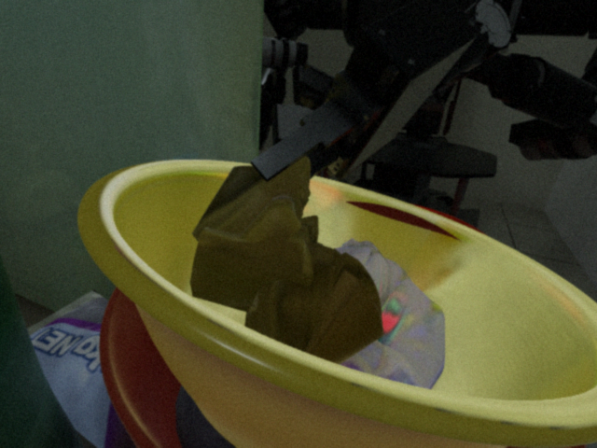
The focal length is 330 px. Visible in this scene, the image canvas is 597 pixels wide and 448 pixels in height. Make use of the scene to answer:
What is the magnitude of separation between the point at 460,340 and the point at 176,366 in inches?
9.48

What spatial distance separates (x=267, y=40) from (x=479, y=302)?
67.5 centimetres

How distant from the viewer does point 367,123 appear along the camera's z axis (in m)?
0.229

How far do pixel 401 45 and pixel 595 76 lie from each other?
583 mm

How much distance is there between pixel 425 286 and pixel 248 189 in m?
0.220

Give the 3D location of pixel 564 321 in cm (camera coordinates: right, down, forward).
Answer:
(17.6, 6.4, 21.4)

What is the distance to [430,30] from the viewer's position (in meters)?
0.216

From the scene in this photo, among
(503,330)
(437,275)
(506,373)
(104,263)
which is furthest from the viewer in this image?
(437,275)

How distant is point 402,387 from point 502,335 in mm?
211

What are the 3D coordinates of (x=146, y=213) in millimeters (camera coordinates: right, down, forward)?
(-111, -8, 247)

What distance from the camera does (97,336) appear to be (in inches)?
18.89

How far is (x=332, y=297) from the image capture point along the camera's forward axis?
8.21 inches

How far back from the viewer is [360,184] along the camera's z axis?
116.8 cm

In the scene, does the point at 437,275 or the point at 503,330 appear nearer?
the point at 503,330

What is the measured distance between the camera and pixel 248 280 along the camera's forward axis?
0.668 ft

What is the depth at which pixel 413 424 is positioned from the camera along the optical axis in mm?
88

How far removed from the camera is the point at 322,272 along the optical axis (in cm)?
21.0

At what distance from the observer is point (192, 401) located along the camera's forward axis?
0.746ft

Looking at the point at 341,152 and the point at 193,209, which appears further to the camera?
the point at 193,209

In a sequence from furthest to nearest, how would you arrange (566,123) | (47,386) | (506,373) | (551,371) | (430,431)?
(566,123)
(47,386)
(506,373)
(551,371)
(430,431)

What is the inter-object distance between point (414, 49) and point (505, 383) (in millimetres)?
228

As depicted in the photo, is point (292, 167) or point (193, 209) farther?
point (193, 209)

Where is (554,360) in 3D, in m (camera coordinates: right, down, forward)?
(0.156, 0.083, 0.198)
